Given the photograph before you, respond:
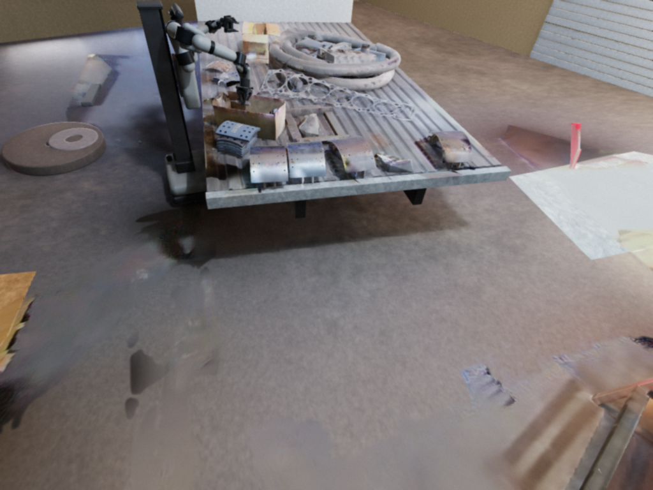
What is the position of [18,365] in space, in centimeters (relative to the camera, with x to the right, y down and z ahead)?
(-148.0, 57.7, 174.5)

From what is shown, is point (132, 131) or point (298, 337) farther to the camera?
point (132, 131)

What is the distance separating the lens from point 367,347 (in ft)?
6.386

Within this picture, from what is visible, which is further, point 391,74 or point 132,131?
point 132,131

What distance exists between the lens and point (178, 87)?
2253mm

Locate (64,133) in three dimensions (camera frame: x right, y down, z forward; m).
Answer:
(-2.207, -0.936, 3.056)

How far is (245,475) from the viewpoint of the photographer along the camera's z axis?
4.893ft

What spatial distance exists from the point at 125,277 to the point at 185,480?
120.0 centimetres

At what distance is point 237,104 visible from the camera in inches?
89.36

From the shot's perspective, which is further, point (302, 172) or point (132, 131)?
point (132, 131)

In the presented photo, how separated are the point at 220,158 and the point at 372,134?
96.4cm

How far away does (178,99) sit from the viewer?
91.19 inches

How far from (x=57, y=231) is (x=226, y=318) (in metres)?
1.367

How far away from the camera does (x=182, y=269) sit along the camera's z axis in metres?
2.235

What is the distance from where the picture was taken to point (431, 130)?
242.1cm

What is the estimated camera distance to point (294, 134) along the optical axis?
2.198 m

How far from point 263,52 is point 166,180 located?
51.27 inches

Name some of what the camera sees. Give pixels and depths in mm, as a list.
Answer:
- open box (252, 36): 2842 mm
- curved silvery metal plate (304, 167): 1835 mm
- silver cylinder head gasket (332, 102): 2585 mm
